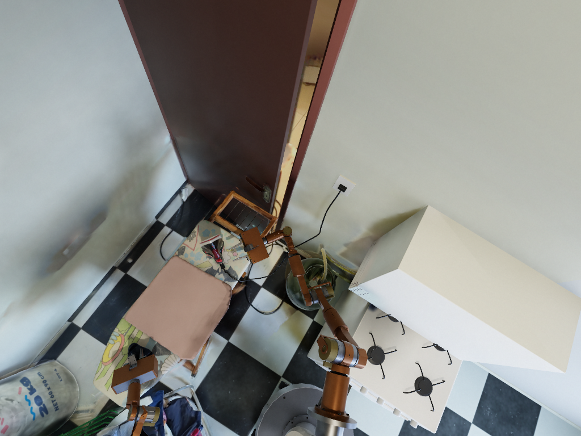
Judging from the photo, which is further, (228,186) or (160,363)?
(228,186)

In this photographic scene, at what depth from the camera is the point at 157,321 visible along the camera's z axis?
149.7cm

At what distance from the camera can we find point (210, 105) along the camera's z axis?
1289 mm

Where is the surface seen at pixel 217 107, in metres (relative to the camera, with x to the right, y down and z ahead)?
(-0.278, -0.421, 1.258)

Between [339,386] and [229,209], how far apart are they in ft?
4.898

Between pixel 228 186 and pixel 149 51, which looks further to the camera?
pixel 228 186

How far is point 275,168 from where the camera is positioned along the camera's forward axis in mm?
1324

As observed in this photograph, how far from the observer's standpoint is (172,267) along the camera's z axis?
1.582 metres

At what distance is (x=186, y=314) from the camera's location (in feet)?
4.995

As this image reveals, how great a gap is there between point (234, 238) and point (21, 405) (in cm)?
132.7

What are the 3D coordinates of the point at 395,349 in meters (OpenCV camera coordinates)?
(0.487, 0.608, 1.526)

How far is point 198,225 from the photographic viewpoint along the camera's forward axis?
1671 mm

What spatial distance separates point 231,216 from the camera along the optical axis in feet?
7.951

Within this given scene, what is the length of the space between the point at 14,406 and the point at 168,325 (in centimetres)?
90.0

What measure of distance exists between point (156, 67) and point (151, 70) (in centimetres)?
6.7

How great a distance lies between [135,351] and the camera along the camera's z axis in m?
1.372

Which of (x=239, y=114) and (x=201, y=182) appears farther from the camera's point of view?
(x=201, y=182)

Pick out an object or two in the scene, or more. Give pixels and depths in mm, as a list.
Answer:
- pink cloth (196, 307): 1537 mm
- navy garment (177, 407): 1782 mm
